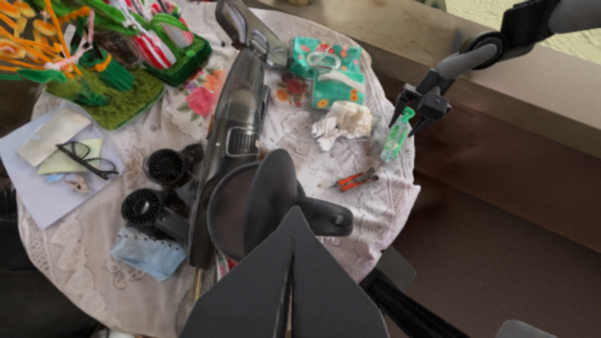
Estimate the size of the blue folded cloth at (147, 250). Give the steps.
Actual size ≈ 14.3 cm
Endpoints: (117, 234), (177, 266)
Size in the image = √((177 - 117)² + (266 - 234)²) = 68 px
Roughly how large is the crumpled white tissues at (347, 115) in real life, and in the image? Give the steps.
Actual size ≈ 12.8 cm
Endpoints: (330, 108), (372, 126)
Size in the image = √((372 - 330)² + (126 - 108)²) = 46 px
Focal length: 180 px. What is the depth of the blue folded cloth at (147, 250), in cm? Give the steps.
Distance = focal length · actual size / size in the image = 180 · 14.3 / 68 = 37.9 cm
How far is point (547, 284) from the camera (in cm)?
112.0
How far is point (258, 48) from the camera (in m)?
0.452
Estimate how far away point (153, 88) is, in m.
0.496
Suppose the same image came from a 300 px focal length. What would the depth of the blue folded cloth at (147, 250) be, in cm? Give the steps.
Distance = focal length · actual size / size in the image = 300 · 14.3 / 68 = 63.1 cm
